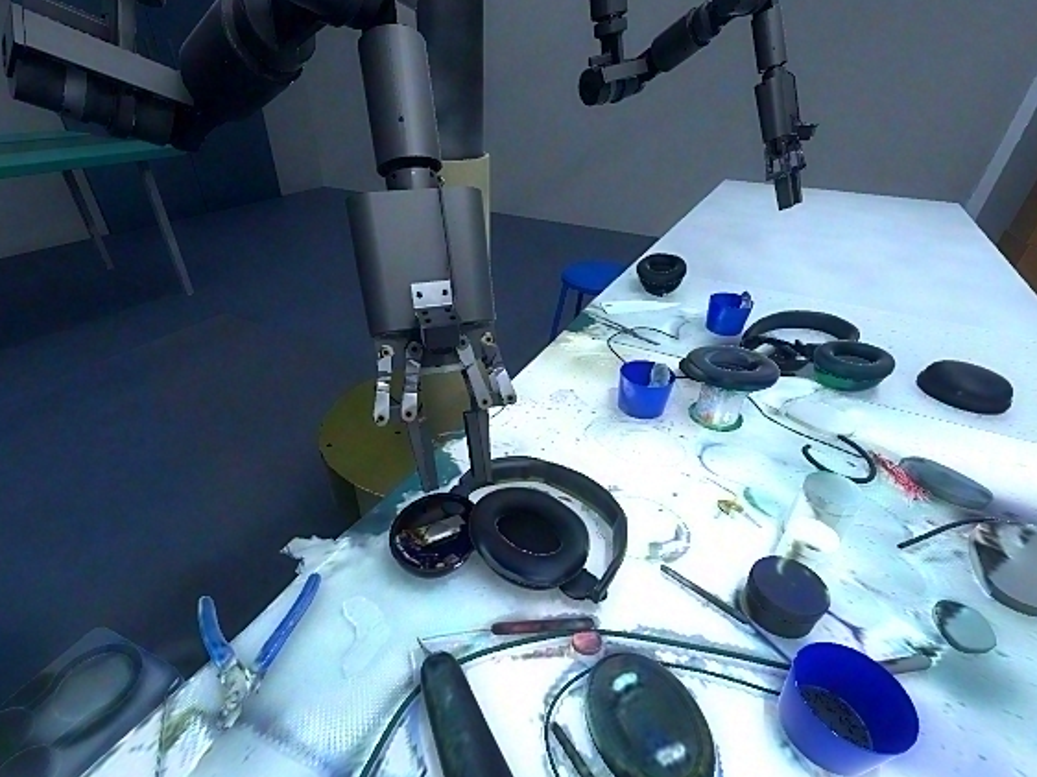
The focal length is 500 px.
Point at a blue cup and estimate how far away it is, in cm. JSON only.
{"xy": [840, 691], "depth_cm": 33.6}
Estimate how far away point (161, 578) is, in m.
1.284
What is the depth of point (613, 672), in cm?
34.2
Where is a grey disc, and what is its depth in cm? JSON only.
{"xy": [1030, 552], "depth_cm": 43.0}
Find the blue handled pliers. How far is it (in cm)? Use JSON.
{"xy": [218, 646], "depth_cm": 35.2}
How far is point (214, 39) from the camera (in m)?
0.369
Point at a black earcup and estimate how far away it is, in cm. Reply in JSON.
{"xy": [967, 381], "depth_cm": 62.1}
